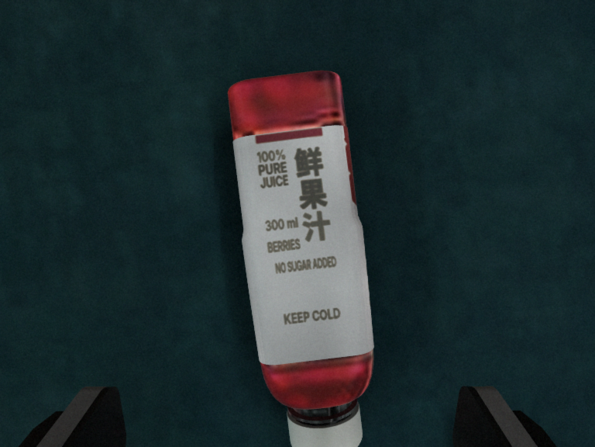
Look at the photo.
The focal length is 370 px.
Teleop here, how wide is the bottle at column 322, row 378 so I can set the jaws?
2.2 in
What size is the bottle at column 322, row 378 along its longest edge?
6.7 in
